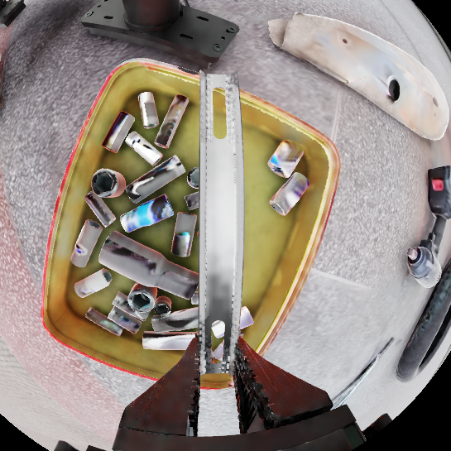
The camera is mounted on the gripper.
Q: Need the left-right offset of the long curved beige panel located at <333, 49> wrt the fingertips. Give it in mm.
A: 171 mm right
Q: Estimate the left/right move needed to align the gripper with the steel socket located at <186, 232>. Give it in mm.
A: 22 mm left
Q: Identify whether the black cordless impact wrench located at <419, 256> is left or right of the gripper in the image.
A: right
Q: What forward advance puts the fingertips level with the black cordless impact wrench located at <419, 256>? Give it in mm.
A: 90 mm
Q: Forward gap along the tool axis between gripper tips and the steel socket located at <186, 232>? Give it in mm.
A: 78 mm
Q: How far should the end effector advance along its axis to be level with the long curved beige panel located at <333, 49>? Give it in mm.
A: 99 mm
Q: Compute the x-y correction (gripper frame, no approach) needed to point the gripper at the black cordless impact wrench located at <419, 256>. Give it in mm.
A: 385 mm right; 20 mm down
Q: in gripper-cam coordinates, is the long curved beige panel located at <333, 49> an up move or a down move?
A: up
